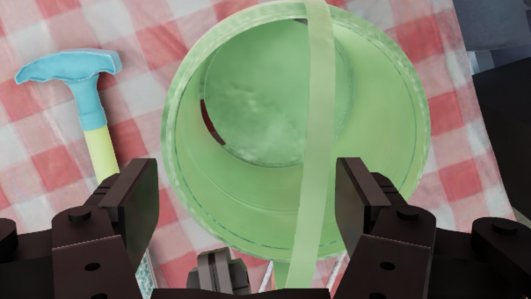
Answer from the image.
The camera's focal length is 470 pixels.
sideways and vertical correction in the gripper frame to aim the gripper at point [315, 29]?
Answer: right 1.1 inches, up 1.8 inches
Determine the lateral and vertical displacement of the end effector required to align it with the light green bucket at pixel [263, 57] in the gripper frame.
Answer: right 0.4 inches, up 0.5 inches
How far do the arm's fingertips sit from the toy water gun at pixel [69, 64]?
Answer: 9.2 inches
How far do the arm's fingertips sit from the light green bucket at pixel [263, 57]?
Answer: 8.5 inches
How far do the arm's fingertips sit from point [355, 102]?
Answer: 9.1 inches
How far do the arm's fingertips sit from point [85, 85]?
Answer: 8.8 inches
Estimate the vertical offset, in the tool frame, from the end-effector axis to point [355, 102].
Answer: down 0.9 inches
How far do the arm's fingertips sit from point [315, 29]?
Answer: 3.1 inches
